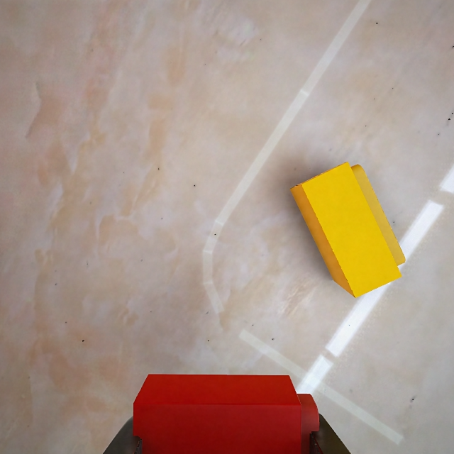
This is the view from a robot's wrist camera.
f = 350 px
Operator: How far do the fingertips need to slide left or right to match up with the yellow toy brick at 374,259? Measure in centimetres. Reply in plain English.
Robot: The side offset from the fingertips to the yellow toy brick at 374,259 works out to 5 centimetres to the right.
Operator: Guess how far the yellow toy brick at 374,259 is from the lens. Measure in centimetres. Reply in plain English.
Robot: The image puts the yellow toy brick at 374,259 at a depth of 13 centimetres.
